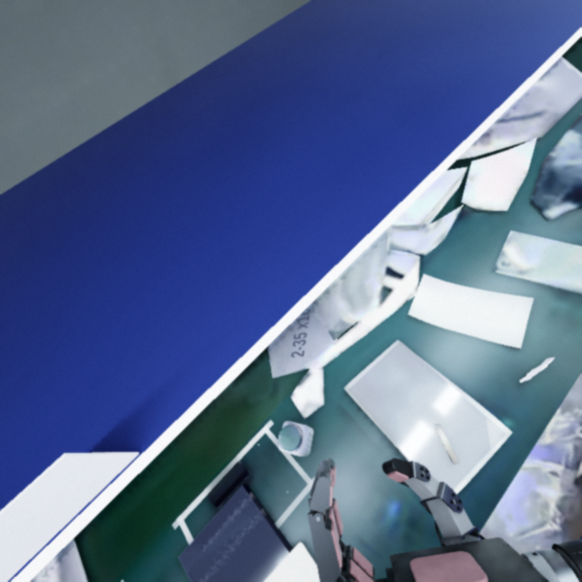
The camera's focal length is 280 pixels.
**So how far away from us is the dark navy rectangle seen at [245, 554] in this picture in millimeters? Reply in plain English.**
The dark navy rectangle seen at [245, 554] has a depth from the camera of 497 millimeters.

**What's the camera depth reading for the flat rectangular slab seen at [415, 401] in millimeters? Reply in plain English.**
The flat rectangular slab seen at [415, 401] is at a depth of 554 millimeters.

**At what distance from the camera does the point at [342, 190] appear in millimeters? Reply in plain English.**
The depth at the point at [342, 190] is 365 millimeters.

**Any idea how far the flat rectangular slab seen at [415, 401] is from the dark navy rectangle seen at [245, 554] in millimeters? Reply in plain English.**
The distance separating the flat rectangular slab seen at [415, 401] and the dark navy rectangle seen at [245, 554] is roughly 413 millimeters.

